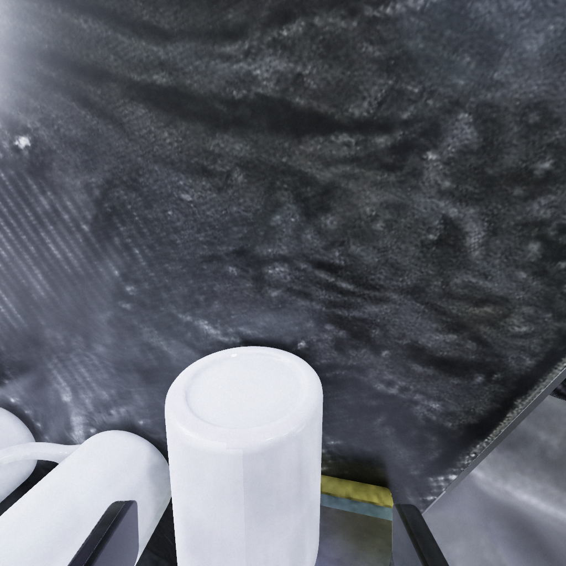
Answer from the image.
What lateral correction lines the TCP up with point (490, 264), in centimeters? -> 9.9 cm right
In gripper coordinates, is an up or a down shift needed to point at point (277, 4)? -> Up
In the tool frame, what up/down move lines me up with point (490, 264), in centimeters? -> 8.9 cm up
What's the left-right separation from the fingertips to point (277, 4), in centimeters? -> 0.4 cm right
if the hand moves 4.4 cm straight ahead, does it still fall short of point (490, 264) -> No
